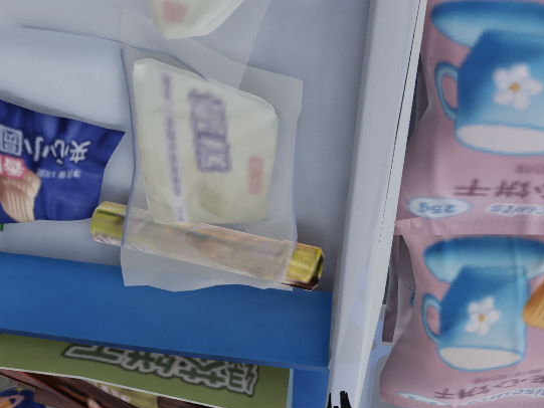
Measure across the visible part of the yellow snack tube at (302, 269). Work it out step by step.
Real size ≈ 2.5 cm
Edges: (298, 288), (309, 245)
Size in pixels = √((309 - 298)² + (288 - 245)²) = 44 px
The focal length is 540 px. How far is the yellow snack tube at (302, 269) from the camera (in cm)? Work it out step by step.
Depth = focal length × real size / size in pixels = 540 × 2.5 / 44 = 30.7 cm
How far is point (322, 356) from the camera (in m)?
0.298
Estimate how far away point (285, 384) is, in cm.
29.8
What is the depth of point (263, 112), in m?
0.255
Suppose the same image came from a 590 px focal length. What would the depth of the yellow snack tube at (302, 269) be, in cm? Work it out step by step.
Depth = focal length × real size / size in pixels = 590 × 2.5 / 44 = 33.5 cm
